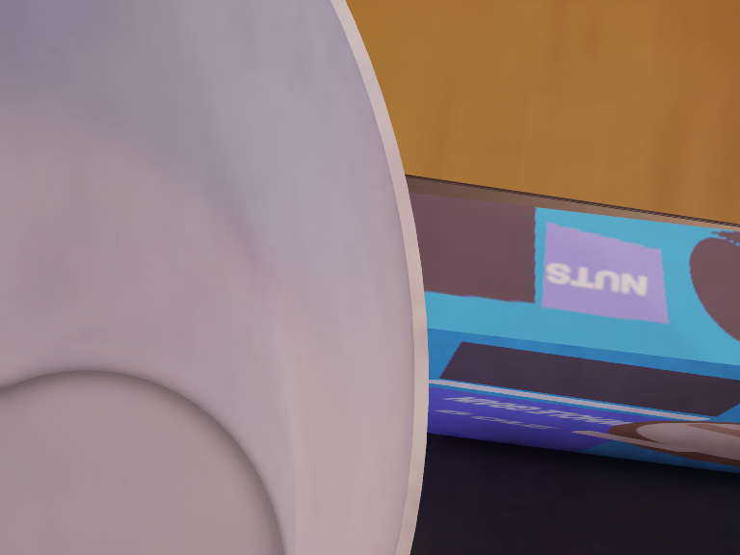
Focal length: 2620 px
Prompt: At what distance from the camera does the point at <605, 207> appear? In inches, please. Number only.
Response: 33

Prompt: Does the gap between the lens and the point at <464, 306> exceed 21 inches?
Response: Yes

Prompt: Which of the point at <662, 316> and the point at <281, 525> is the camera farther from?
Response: point at <281, 525>

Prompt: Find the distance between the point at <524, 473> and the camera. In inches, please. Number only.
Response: 32

